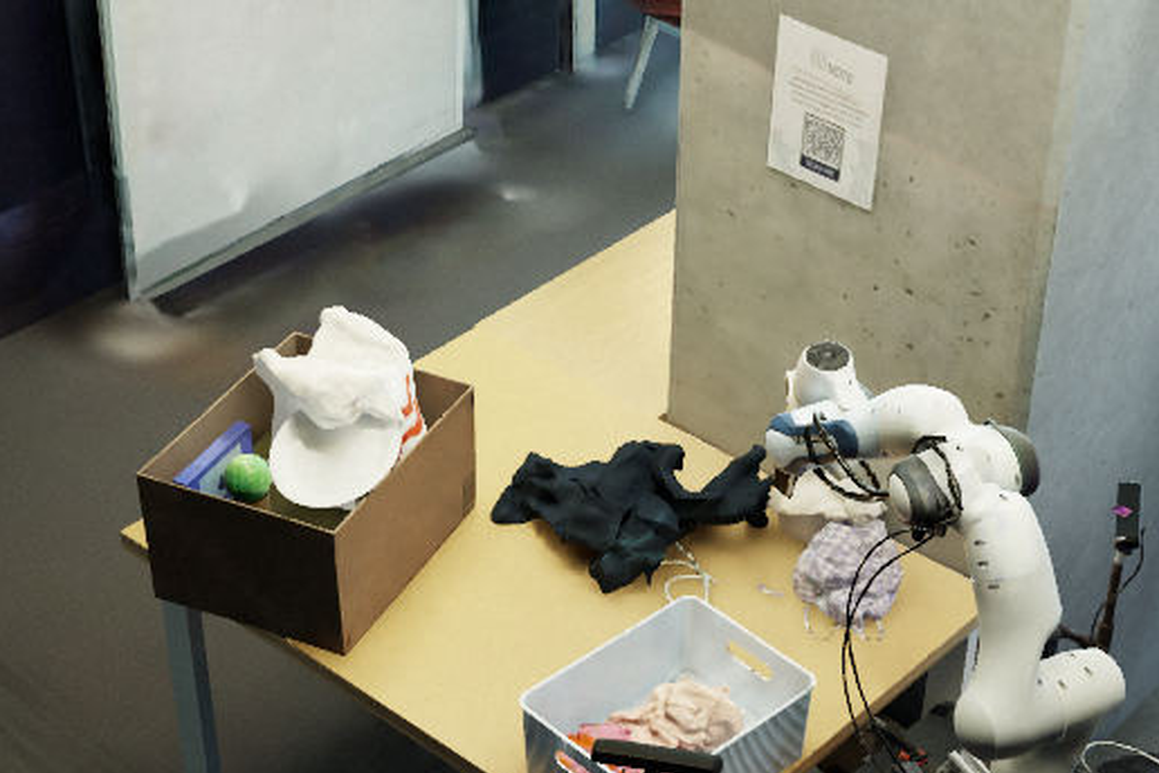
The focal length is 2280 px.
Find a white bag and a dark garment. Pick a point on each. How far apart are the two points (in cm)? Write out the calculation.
White bag: at (317, 380), depth ≈ 373.0 cm
Dark garment: at (609, 506), depth ≈ 390.3 cm
Gap in the image plane ≈ 52.1 cm
Depth gap = 390.3 - 373.0 = 17.3 cm
Distance = √(gap in the image plane² + depth gap²) = √(52.1² + 17.3²) = 54.9 cm
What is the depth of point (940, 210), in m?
3.659
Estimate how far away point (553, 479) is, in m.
4.038
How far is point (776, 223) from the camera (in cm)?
392.1
